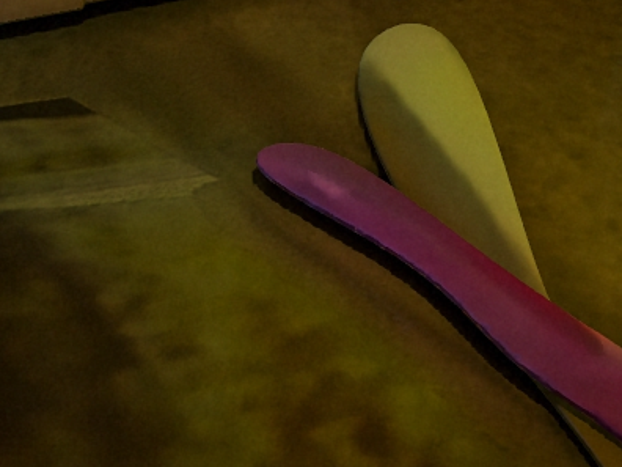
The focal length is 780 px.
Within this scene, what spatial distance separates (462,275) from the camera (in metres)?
0.16

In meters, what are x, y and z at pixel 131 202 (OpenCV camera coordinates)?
(-0.045, -0.008, 0.197)

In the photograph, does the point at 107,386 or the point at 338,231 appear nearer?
the point at 107,386

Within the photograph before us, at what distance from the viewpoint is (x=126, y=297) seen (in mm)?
177

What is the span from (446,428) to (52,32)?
18.1 centimetres

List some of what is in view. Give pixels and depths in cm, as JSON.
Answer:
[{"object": "knife", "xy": [515, 326], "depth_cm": 15.1}]

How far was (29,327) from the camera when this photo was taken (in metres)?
0.17

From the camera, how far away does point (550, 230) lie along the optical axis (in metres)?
0.18

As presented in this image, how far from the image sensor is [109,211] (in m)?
0.20

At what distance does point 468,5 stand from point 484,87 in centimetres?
4.1

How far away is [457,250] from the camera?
16.5 cm

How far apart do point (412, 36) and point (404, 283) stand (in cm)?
8.6

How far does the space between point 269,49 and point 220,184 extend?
0.06 metres

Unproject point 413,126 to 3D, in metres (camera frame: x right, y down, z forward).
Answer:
(0.026, -0.027, 0.197)

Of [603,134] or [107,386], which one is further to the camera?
[603,134]

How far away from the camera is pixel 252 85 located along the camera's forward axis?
0.734 feet

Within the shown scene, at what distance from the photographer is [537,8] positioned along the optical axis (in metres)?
0.24

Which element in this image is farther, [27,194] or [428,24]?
[428,24]
